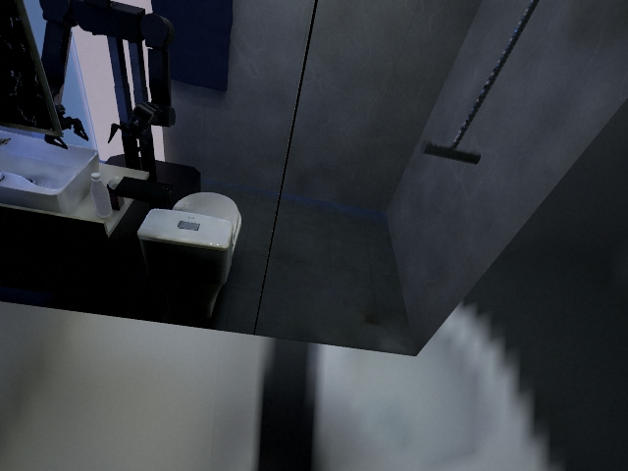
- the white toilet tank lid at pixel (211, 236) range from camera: 1.5 meters
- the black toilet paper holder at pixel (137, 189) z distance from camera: 1.3 meters
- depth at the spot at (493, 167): 1.6 meters
